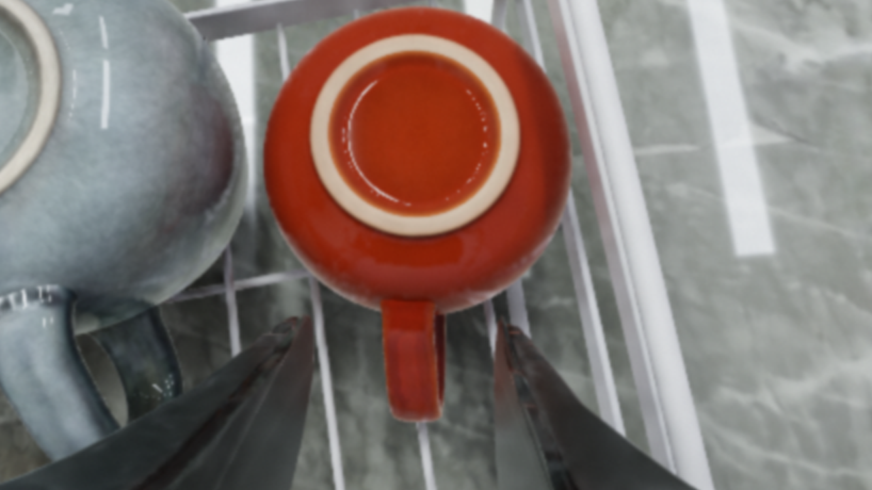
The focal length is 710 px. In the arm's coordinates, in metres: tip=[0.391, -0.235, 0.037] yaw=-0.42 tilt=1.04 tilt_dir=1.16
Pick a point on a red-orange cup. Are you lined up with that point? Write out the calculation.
Red-orange cup: at (396, 200)
Spot straight below the gripper: (414, 312)
Error right in the image: about -0.005 m
Error up in the image: about 0.025 m
Image right, in the arm's axes = (cos(yaw), sin(yaw)) = (cos(-0.42), sin(-0.42)) = (0.913, -0.408)
Image up, in the arm's axes = (-sin(yaw), cos(yaw)) = (0.408, 0.913)
Move = error right * image right + error up * image up = -0.005 * (0.913, -0.408) + 0.025 * (0.408, 0.913) = (0.006, 0.025) m
Goal = tip + move = (0.391, -0.235) + (0.006, 0.025) = (0.397, -0.210) m
Distance to move = sqrt(0.006^2 + 0.025^2) = 0.026 m
Lined up (within 0.02 m)? 0.026 >= 0.02, so no
